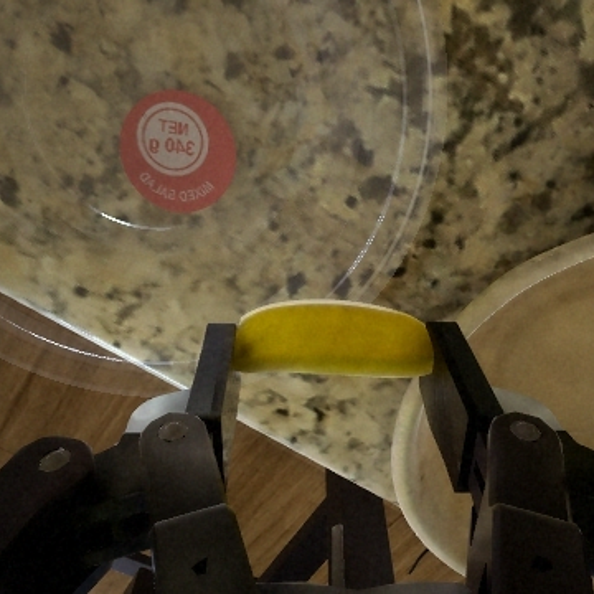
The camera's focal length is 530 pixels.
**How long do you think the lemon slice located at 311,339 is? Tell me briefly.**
It's 5 centimetres long.

